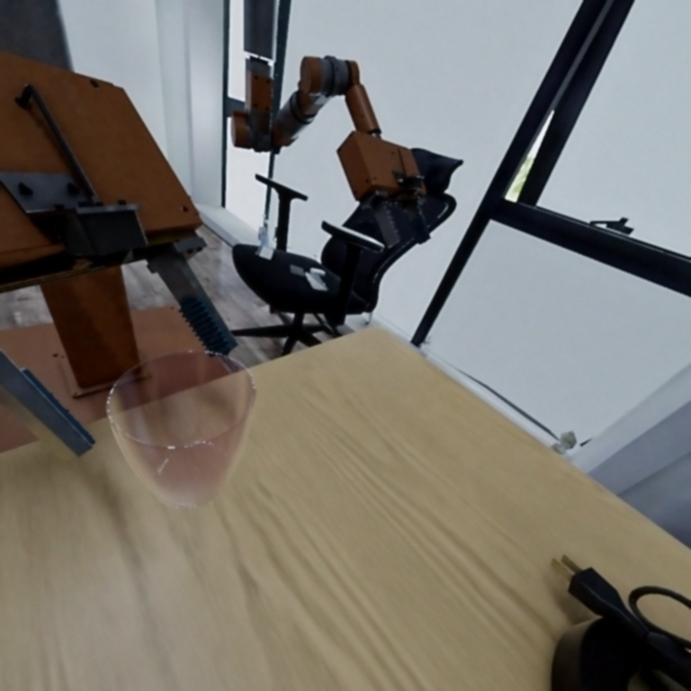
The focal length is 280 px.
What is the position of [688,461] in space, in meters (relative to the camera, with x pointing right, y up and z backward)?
(1.088, -0.366, -0.899)

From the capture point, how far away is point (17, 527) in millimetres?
171

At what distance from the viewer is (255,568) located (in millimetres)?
186

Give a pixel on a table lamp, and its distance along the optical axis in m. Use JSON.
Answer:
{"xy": [631, 642], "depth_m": 0.185}

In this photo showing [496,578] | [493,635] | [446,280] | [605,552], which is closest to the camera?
[493,635]

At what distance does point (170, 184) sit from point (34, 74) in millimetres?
66

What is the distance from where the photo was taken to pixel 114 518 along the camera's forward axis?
0.187 meters

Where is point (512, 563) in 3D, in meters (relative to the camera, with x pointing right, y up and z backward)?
(0.136, -0.178, -0.231)

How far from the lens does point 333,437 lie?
28.2 cm

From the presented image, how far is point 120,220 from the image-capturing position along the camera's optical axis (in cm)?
12.5

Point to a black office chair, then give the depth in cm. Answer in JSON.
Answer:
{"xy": [350, 267], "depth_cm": 100.2}

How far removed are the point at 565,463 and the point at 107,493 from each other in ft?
1.487

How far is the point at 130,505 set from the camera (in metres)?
0.195

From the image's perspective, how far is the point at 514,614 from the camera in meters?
0.203

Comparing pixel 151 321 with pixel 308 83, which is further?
pixel 151 321

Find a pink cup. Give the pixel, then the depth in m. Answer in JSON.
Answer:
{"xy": [207, 419], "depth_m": 0.230}

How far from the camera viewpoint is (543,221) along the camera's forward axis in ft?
3.783

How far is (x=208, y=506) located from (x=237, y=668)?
89 mm

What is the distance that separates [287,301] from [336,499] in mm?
827

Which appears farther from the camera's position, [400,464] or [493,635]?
[400,464]
